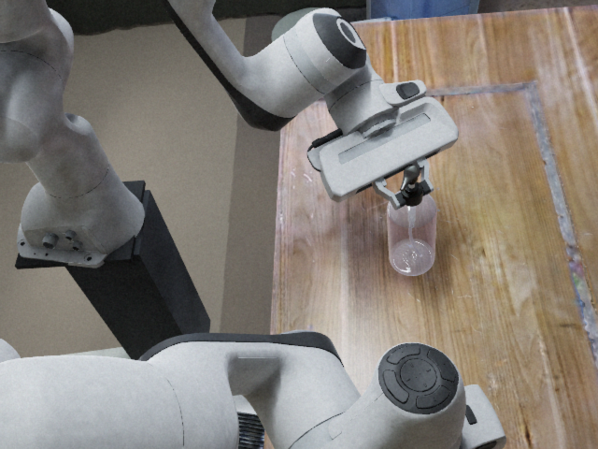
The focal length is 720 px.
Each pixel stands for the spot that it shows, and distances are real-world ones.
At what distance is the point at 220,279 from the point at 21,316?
0.621 m

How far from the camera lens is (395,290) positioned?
1109mm

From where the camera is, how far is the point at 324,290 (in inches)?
44.26

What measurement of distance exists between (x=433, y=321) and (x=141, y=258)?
501mm

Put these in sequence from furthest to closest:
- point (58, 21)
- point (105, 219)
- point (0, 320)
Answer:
point (0, 320)
point (105, 219)
point (58, 21)

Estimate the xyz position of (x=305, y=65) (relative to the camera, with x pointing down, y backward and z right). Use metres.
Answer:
(-0.200, -0.901, 0.008)

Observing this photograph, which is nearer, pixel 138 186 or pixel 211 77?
pixel 138 186

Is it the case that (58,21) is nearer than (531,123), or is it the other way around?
(58,21)

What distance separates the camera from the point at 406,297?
1.099 meters

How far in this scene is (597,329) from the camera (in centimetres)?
103.1

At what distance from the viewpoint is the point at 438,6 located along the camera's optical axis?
2.287 metres

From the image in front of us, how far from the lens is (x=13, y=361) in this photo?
40.2cm

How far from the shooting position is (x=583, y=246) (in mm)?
1114

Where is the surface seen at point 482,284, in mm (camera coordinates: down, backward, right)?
(92, -1096, 281)

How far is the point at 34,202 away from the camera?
1183 millimetres

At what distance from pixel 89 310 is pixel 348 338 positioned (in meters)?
1.319

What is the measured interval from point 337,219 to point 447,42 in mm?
474
